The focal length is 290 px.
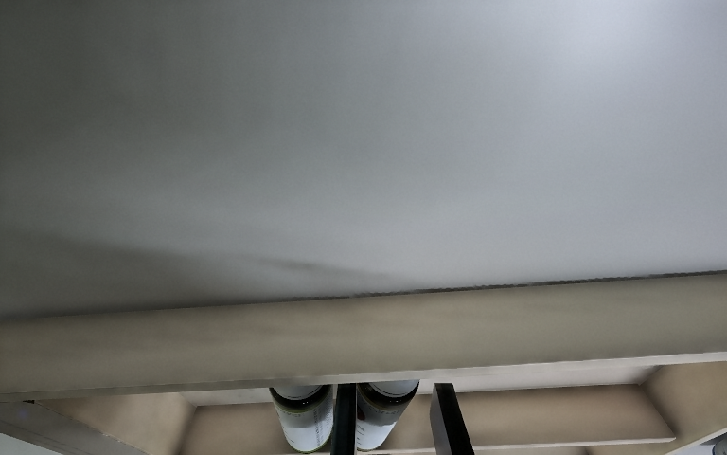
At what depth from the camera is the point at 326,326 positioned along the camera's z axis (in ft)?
0.305

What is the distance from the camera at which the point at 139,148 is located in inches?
2.60

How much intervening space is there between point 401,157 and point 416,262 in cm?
3.7

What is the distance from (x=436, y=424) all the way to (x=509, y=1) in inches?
4.88

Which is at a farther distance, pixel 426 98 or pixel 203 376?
pixel 203 376

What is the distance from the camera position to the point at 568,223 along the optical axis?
83 mm

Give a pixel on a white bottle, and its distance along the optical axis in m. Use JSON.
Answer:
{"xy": [308, 418], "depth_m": 0.106}

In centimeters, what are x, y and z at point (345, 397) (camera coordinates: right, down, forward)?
(-0.7, 6.1, 10.3)

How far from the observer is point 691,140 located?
0.067 metres

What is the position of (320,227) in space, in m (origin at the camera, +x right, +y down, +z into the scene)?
(-0.012, 0.000, 0.082)

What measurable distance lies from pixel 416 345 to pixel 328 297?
0.035 metres

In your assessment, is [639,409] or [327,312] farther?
[639,409]

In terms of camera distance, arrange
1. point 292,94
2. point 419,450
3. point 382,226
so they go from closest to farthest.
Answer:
1. point 292,94
2. point 382,226
3. point 419,450

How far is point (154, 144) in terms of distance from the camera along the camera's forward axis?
2.58 inches

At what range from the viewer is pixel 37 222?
79mm

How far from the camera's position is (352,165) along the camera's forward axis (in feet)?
0.229

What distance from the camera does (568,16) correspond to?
52 millimetres

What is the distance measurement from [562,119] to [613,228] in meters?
0.044
